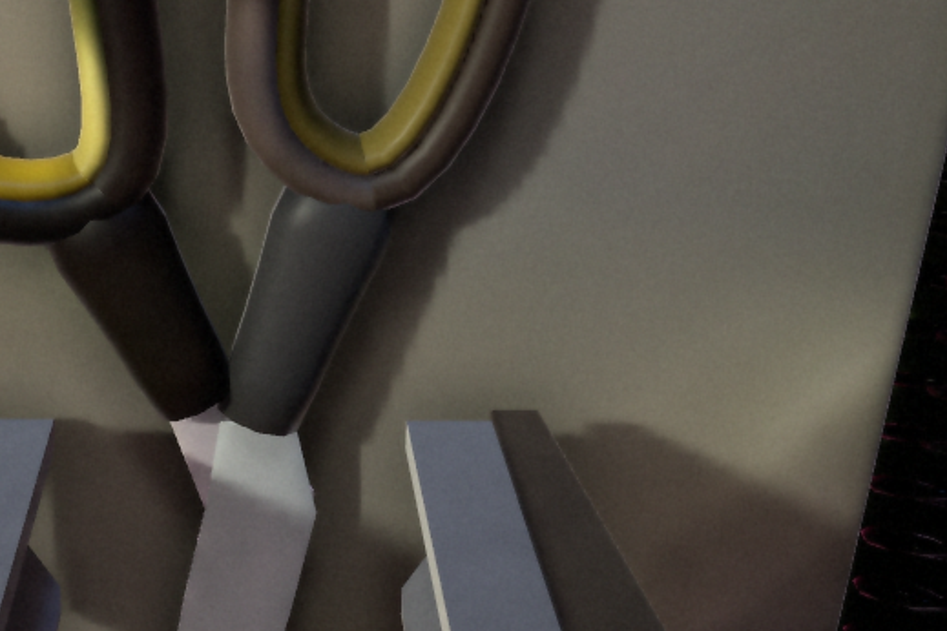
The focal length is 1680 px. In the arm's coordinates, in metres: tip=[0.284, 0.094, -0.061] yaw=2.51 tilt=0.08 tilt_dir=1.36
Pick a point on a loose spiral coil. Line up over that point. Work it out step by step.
Loose spiral coil: at (867, 589)
Where the gripper would land: (229, 485)
Offset right in the picture ≈ 0.072 m
Offset up in the picture ≈ -0.027 m
Picture right, in the arm's axes = (cos(yaw), sin(yaw)) = (cos(2.51), sin(2.51)) = (-0.807, 0.590)
Picture up, in the arm's axes = (-sin(yaw), cos(yaw)) = (-0.590, -0.807)
Move = offset right × picture right + offset up × picture up = 0.072 × (-0.807, 0.590) + (-0.027) × (-0.590, -0.807) = (-0.042, 0.064) m
New position = tip + move = (0.284, 0.094) + (-0.042, 0.064) = (0.242, 0.158) m
Distance to move = √((-0.042)² + 0.064²) = 0.077 m
Lined up before moving (within 0.02 m)? 0.077 ≥ 0.02, so no
